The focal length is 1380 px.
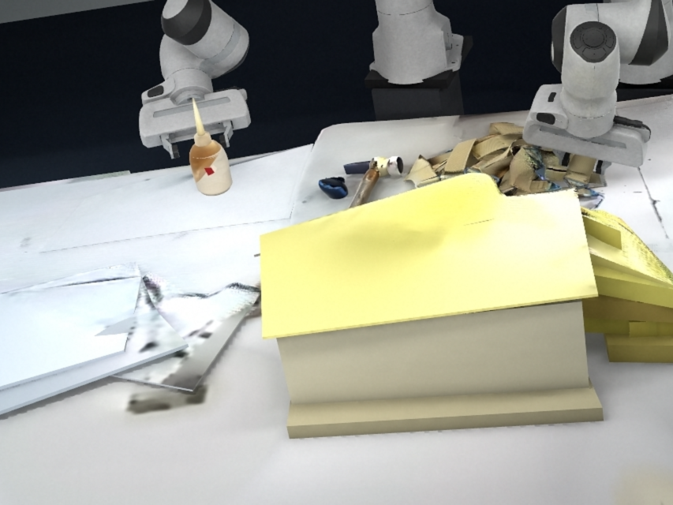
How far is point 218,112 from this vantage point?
8.231 ft

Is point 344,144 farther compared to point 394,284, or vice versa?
point 344,144

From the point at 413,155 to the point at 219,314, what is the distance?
53.3 cm

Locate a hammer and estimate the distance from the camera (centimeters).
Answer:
(378, 169), 239.5 centimeters

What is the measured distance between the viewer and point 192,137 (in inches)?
99.15

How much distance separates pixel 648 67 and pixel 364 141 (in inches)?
21.28

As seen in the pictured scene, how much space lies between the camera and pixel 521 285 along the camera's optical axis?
1.778 m

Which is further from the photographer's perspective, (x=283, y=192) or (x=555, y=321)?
(x=283, y=192)

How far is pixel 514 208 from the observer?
6.404 feet

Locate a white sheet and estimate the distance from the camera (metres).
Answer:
(141, 214), 2.454 metres

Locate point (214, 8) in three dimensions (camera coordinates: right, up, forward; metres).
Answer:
(-0.222, 0.443, 2.511)

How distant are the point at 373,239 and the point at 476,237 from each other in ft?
0.509

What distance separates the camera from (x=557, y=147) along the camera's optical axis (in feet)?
7.399

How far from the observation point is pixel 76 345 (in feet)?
6.860

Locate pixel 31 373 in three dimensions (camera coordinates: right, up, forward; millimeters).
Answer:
(-451, -179, 2046)

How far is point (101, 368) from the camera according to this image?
2033 millimetres

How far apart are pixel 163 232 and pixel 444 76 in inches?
26.42

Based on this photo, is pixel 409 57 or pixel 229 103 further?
pixel 409 57

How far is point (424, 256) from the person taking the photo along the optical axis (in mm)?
1904
